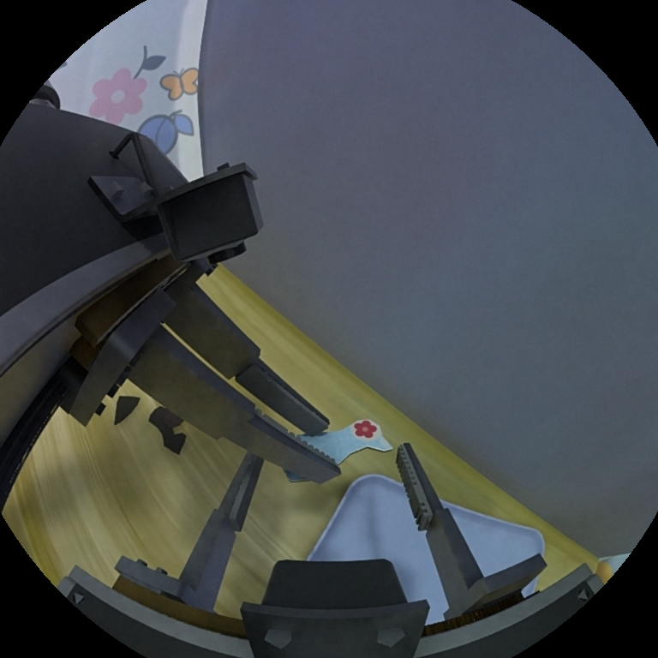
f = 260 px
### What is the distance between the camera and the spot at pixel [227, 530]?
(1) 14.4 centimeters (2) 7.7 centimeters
2

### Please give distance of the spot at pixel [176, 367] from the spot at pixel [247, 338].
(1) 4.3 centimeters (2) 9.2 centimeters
1

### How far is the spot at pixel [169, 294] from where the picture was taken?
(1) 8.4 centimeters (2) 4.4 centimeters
1

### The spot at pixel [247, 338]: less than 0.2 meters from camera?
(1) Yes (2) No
1

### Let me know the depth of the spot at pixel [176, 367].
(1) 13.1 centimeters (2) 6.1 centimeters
2

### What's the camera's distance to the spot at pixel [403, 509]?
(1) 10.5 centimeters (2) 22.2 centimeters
2

